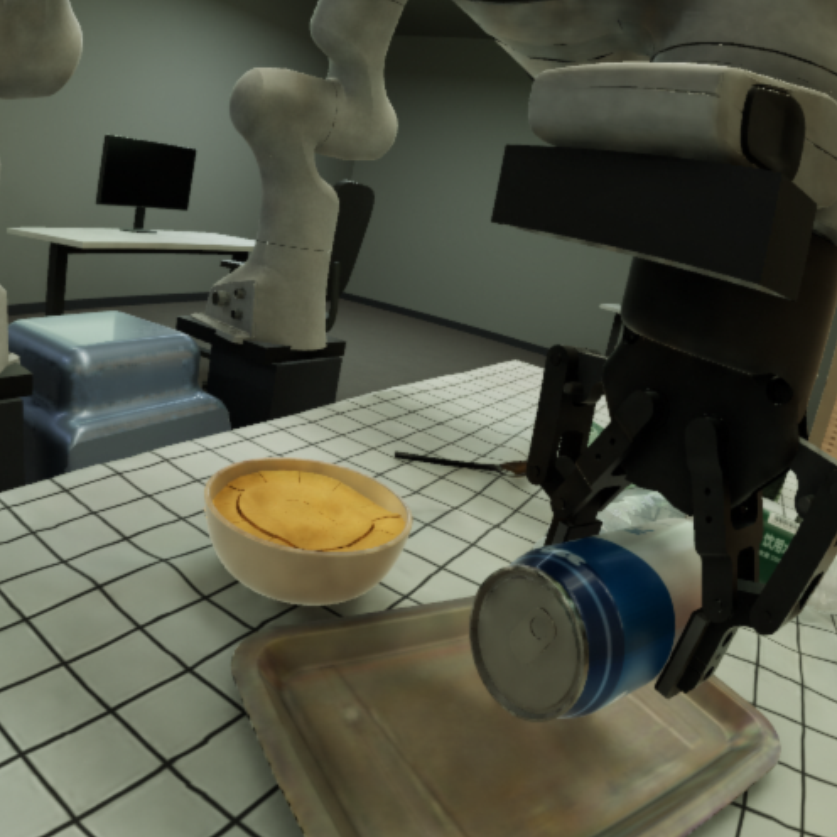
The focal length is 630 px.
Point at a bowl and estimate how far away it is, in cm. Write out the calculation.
Pixel: (233, 550)
Opposite edges: (204, 506), (399, 555)
Apparent size = √((399 - 204)² + (555 - 506)²) = 201 px
True size ≈ 10.4 cm
Depth = focal length · true size / apparent size = 630 · 10.4 / 201 = 32.6 cm
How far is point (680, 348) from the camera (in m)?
0.171
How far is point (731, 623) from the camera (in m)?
0.180
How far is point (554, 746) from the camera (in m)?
0.258
